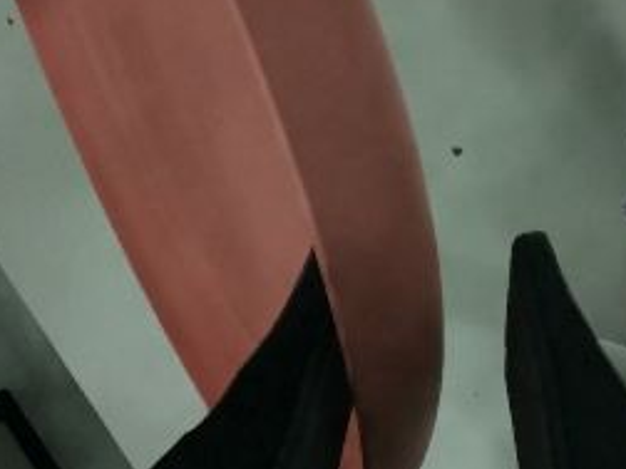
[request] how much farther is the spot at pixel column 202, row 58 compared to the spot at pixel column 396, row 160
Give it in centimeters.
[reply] Approx. 10.3 centimetres
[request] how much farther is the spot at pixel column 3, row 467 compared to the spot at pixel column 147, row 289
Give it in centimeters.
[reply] Approx. 59.4 centimetres
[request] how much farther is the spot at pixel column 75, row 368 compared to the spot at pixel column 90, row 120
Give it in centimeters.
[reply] Approx. 21.4 centimetres
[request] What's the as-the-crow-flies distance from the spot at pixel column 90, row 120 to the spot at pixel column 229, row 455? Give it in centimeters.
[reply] Approx. 19.9 centimetres
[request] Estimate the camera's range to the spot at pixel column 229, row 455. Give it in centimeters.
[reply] Approx. 9.9 centimetres
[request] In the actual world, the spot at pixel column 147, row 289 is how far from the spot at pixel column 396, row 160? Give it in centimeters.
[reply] Approx. 17.9 centimetres
